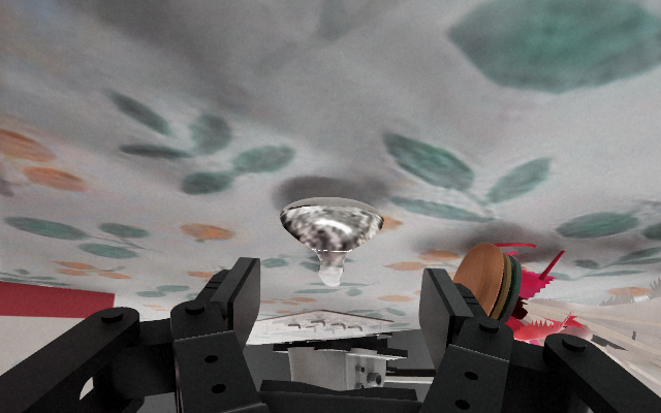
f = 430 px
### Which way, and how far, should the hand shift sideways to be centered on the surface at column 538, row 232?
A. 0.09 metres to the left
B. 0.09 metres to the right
B. 0.09 metres to the right

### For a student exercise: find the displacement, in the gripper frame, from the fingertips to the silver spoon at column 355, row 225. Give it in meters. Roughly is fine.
0.01 metres to the right / 0.01 metres up / 0.03 metres forward

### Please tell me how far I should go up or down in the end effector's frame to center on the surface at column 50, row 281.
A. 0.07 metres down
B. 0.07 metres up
A. 0.07 metres down

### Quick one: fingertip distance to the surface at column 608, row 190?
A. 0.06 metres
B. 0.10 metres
B. 0.10 metres

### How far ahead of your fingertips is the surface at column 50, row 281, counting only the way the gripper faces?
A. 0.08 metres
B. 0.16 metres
B. 0.16 metres

